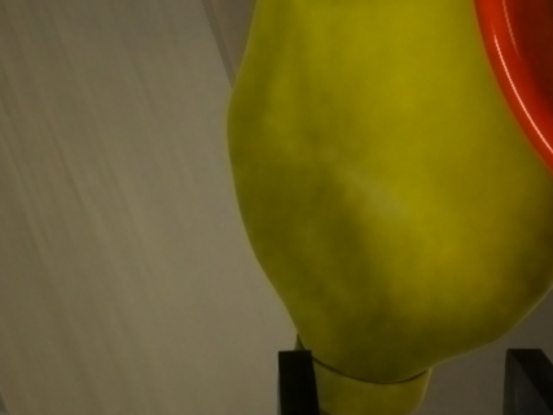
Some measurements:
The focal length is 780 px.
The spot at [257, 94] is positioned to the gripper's left.
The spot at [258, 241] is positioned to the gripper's left.
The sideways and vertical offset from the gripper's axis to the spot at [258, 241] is 3 cm left and 3 cm up.
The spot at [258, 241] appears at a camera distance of 18 cm.
